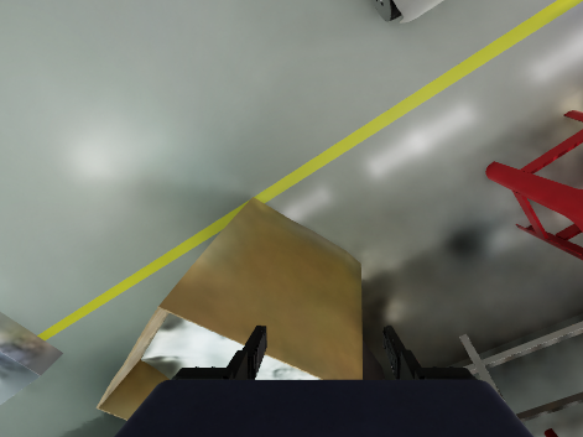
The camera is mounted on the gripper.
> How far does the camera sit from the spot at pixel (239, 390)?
It's 12.0 cm away.
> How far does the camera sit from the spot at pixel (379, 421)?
It's 9.9 cm away.
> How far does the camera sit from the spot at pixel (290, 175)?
It's 107.4 cm away.
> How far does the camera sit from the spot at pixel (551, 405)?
It's 121.9 cm away.
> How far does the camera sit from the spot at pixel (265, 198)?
It's 112.6 cm away.
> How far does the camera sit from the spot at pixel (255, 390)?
It's 11.9 cm away.
